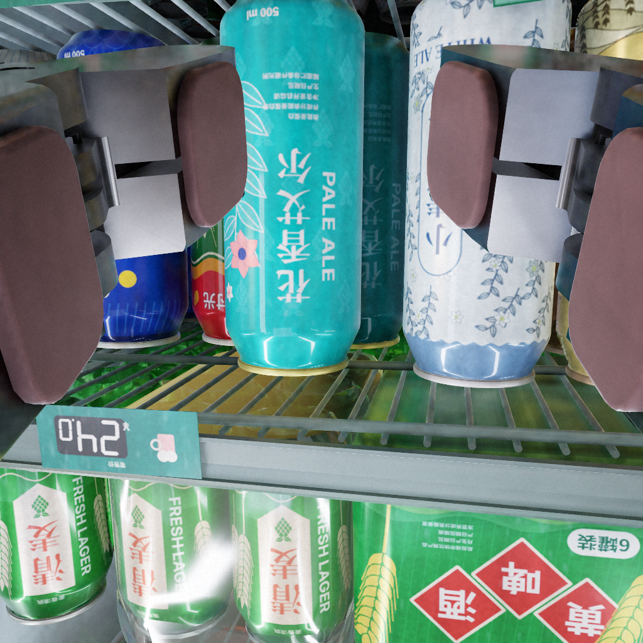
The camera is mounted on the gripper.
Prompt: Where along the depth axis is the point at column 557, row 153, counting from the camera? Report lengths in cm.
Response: Approximately 10.2 cm

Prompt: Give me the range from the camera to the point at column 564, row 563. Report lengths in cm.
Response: Approximately 25.7 cm

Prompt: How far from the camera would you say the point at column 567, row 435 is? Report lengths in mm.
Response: Approximately 255 mm

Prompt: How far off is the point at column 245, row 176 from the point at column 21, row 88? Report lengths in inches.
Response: Approximately 2.8 in

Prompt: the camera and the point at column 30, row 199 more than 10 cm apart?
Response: No

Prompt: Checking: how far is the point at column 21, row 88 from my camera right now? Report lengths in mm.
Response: Approximately 72 mm

